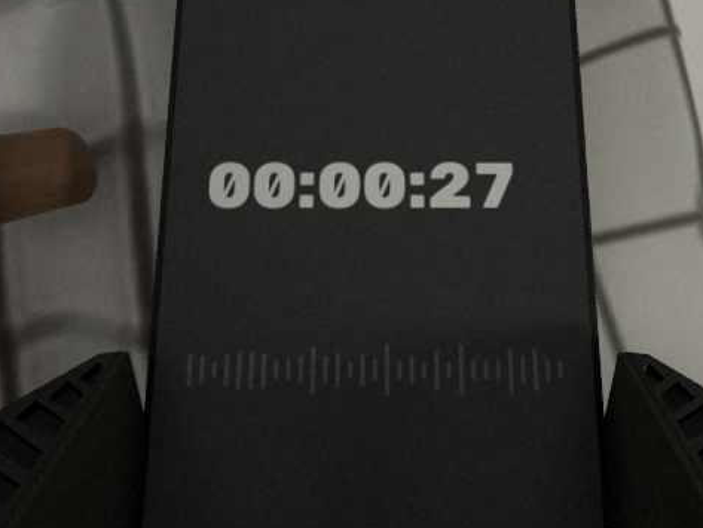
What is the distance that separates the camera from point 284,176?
10.2 centimetres

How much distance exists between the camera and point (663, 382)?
3.18 inches

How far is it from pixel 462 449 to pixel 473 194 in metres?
0.042

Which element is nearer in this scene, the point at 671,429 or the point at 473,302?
the point at 671,429

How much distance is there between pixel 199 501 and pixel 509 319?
57 millimetres

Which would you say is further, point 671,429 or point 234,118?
point 234,118

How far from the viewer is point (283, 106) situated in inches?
4.10

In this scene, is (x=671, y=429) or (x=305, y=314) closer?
(x=671, y=429)

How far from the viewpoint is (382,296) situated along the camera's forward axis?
97mm

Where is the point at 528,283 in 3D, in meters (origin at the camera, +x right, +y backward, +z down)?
(0.030, -0.096, 0.003)

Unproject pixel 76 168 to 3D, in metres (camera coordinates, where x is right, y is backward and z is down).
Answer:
(-0.062, -0.138, -0.022)

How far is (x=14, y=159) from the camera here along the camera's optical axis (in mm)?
134

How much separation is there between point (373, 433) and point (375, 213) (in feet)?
0.118

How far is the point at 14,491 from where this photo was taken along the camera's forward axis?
72 mm

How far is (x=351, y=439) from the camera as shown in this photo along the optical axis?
0.308 feet

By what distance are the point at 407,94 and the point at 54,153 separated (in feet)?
0.269

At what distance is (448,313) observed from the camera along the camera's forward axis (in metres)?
0.096
